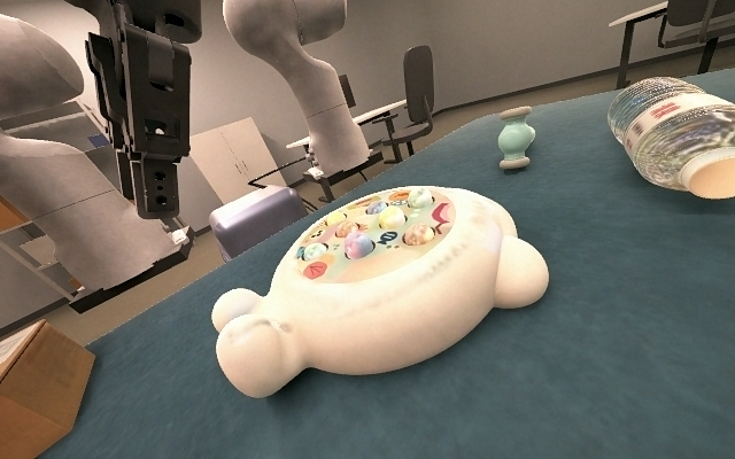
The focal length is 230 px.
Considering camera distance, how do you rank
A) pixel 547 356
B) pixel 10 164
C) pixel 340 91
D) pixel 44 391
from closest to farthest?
pixel 547 356, pixel 44 391, pixel 10 164, pixel 340 91

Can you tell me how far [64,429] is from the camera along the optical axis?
0.18m

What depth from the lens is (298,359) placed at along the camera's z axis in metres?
0.14

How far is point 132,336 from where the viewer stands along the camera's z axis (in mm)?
275

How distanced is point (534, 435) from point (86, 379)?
0.38 metres

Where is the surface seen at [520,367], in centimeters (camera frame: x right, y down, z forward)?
(8.1, 7.3, 12.3)

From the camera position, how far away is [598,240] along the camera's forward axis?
0.577 feet

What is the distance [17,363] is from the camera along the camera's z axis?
18.4 centimetres

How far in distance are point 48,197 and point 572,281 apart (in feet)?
2.12

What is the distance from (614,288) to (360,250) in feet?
0.52

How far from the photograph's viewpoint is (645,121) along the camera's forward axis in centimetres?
20.5

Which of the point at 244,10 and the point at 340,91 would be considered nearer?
the point at 244,10

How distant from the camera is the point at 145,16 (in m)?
0.13

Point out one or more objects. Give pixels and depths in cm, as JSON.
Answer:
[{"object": "clear plastic water bottle", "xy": [666, 135], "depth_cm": 17.6}, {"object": "white animal toy game", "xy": [362, 301], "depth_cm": 13.5}, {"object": "green hammer", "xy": [520, 131], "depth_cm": 29.2}]

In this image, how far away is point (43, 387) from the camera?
18.8 cm

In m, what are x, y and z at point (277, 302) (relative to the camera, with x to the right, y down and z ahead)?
(-0.064, 0.052, 0.165)

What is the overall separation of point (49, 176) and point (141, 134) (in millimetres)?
417

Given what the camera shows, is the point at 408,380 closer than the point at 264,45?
Yes
